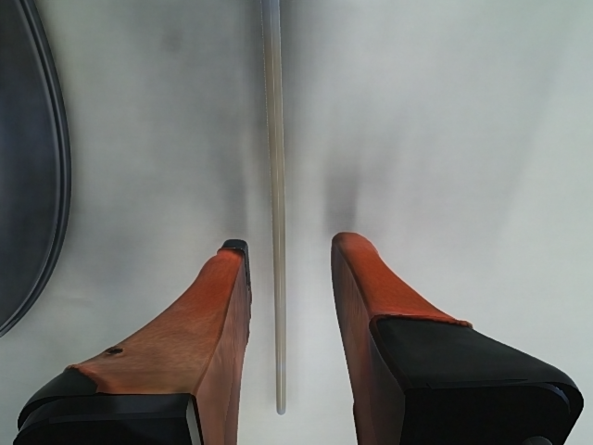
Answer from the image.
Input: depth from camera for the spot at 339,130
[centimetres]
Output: 12.3 cm
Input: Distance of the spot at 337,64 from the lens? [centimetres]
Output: 11.3 cm
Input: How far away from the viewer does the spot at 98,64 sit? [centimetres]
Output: 11.0 cm
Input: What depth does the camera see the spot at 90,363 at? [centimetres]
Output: 6.2 cm
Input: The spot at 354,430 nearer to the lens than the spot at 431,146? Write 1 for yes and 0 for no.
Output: 0
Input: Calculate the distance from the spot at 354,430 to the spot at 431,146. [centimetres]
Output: 15.3 cm
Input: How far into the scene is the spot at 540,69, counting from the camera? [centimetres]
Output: 11.6 cm
